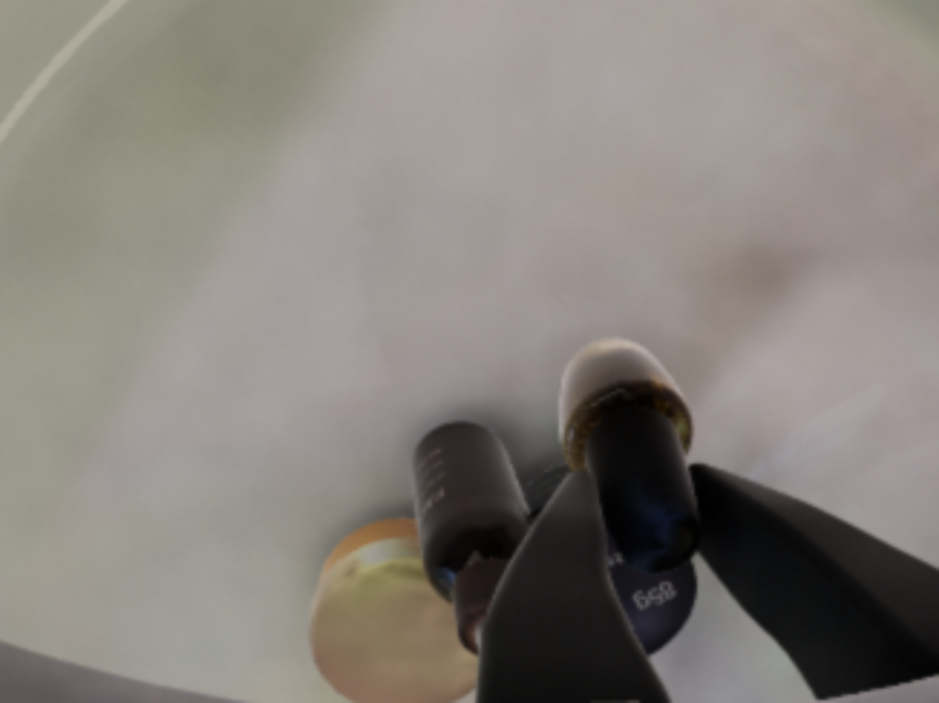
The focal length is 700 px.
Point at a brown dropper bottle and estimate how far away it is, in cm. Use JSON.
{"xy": [465, 462], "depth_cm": 22.7}
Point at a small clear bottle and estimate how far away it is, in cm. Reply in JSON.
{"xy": [609, 378], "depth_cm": 15.8}
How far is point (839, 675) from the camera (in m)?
0.075
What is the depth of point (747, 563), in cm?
11.1
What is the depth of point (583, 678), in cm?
6.3
